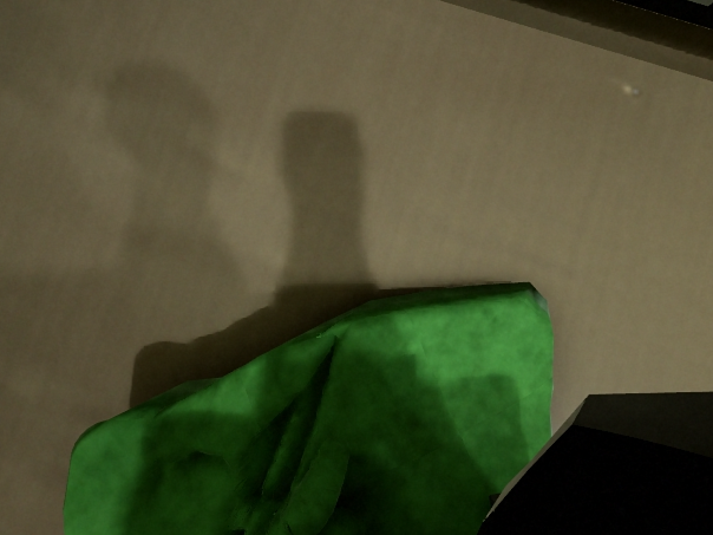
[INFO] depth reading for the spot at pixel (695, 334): 14.0 cm
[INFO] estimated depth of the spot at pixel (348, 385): 10.7 cm
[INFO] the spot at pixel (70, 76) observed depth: 14.2 cm
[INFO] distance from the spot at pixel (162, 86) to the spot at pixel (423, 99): 10.1 cm
